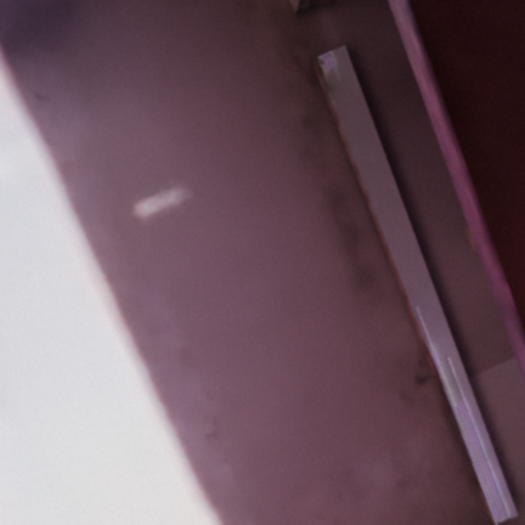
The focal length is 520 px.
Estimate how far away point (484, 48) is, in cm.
20.6
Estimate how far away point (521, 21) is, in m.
0.21
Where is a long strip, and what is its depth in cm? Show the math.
Location: (427, 317)
Edges: (328, 52), (509, 519)
Size in the image = √((509 - 328)² + (519 - 52)²) = 501 px
Physical size ≈ 101.1 cm
Distance = focal length · physical size / size in the image = 520 · 101.1 / 501 = 104.9 cm
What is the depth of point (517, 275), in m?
0.22
